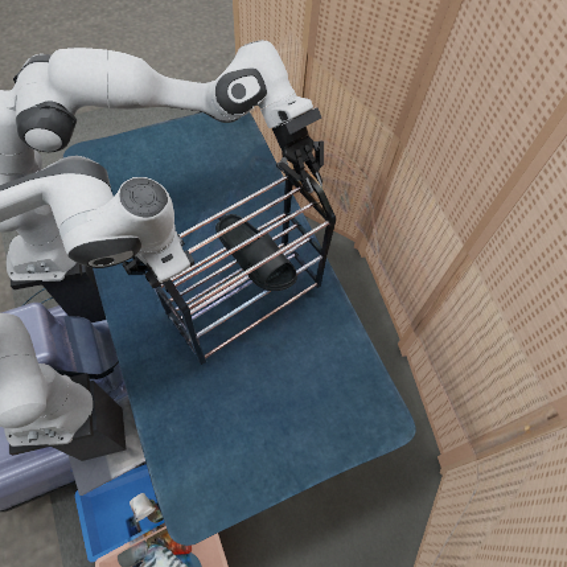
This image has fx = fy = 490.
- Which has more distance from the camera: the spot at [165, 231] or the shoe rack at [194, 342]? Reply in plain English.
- The shoe rack at [194, 342], I'd say.
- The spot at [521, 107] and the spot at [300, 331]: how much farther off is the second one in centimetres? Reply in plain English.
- The spot at [300, 331] is farther by 35 cm.
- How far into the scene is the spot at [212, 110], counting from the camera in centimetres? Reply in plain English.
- Depth: 113 cm.
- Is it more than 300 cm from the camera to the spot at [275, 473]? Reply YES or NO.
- NO
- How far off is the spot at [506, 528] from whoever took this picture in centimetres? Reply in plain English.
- It's about 120 cm away.
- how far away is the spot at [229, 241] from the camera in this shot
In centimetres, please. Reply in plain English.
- It's about 132 cm away.
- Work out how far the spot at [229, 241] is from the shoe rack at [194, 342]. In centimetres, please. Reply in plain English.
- That's roughly 29 cm.
